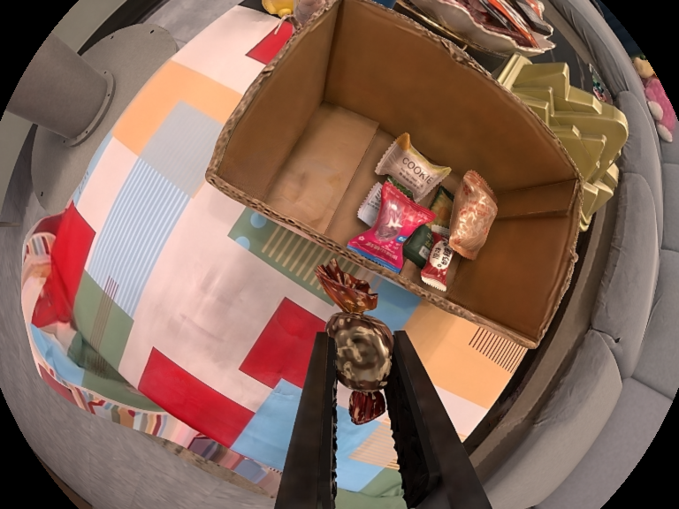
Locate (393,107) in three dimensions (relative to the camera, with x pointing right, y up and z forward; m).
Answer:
(0.051, 0.137, 0.203)

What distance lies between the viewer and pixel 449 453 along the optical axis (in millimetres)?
34

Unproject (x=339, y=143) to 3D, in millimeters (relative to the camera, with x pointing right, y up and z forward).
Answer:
(0, 114, 241)

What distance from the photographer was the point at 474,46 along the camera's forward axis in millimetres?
204

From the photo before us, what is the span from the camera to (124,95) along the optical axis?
304 mm

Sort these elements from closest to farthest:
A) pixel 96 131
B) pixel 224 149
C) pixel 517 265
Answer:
pixel 224 149 → pixel 517 265 → pixel 96 131

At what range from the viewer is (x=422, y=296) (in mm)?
115

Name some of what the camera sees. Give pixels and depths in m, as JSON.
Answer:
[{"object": "tan snack packet", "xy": [477, 216], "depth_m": 0.207}, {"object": "brown twist wrapped candy", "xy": [370, 341], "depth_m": 0.072}, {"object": "red candy packet", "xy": [434, 265], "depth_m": 0.227}, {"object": "pink snack packet", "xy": [391, 237], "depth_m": 0.220}]

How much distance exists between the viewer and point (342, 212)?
25.1 centimetres

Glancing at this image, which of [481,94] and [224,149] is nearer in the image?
[224,149]

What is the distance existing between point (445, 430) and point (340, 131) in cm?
26.1

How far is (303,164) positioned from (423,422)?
0.783ft

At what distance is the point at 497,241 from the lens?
0.742ft

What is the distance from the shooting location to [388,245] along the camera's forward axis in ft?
0.729

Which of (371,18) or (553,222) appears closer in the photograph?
(371,18)

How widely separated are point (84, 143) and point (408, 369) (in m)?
0.660

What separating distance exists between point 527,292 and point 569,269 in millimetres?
43

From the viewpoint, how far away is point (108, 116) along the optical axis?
30.1 centimetres
